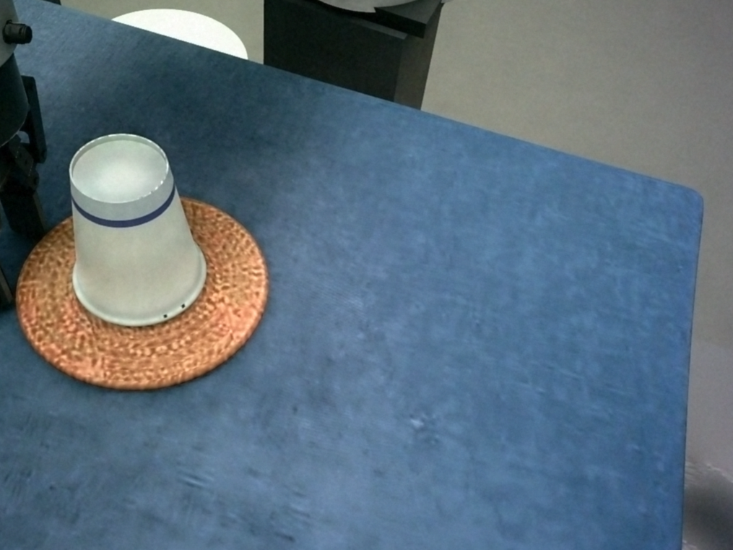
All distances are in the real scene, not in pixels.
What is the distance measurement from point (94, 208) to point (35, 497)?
6.25 inches

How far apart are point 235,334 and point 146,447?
88 mm

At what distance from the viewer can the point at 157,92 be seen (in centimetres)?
63.8

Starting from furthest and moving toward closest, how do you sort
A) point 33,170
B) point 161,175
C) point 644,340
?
point 644,340 > point 33,170 > point 161,175

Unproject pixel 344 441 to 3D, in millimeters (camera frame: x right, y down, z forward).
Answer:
(-13, 98, 468)

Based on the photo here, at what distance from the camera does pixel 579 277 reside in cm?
56.6

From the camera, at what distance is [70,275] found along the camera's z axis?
1.681ft

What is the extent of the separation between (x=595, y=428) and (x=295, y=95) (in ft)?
1.157

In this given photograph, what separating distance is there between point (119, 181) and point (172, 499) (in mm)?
178

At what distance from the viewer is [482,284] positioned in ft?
1.811

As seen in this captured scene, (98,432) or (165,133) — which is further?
(165,133)

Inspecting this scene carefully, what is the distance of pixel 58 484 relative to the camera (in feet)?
1.424

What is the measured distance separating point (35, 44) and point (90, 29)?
0.153 feet

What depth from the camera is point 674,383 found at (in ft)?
1.701

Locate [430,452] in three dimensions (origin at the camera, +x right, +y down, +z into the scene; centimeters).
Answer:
(3.7, 10.4, 47.0)

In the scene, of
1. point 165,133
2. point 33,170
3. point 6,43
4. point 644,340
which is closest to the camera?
point 6,43

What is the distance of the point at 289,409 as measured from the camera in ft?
1.565

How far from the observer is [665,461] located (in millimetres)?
483

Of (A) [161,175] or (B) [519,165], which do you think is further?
(B) [519,165]

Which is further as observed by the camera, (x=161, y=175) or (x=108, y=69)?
(x=108, y=69)

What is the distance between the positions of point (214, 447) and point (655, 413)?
0.898ft

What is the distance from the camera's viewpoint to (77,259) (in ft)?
1.576

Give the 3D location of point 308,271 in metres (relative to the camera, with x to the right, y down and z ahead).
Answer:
(-0.039, -0.002, 0.543)
